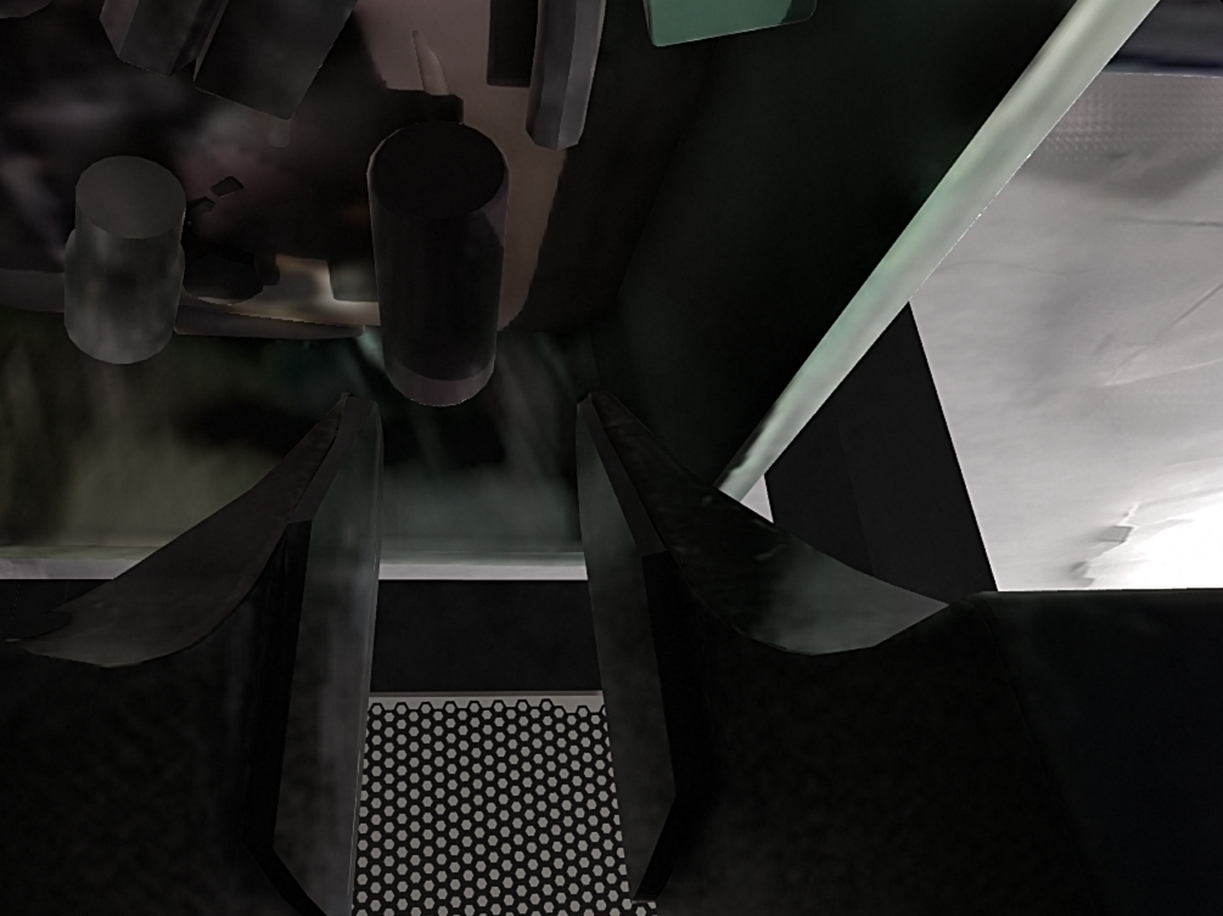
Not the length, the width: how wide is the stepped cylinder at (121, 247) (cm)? 1.6 cm
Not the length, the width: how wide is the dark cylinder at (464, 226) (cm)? 1.7 cm
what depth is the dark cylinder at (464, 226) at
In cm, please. 12.4 cm
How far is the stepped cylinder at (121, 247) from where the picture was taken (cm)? 13.0 cm
